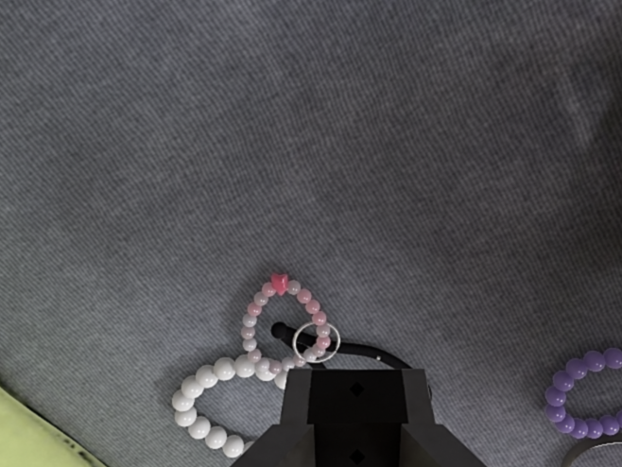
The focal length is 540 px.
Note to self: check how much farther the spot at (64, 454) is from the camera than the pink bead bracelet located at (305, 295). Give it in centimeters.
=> 5.9
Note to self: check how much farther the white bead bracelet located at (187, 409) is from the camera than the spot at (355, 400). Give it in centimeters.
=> 17.4
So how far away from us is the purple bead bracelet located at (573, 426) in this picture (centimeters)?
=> 26.0
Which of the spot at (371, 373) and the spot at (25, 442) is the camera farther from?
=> spot at (25, 442)
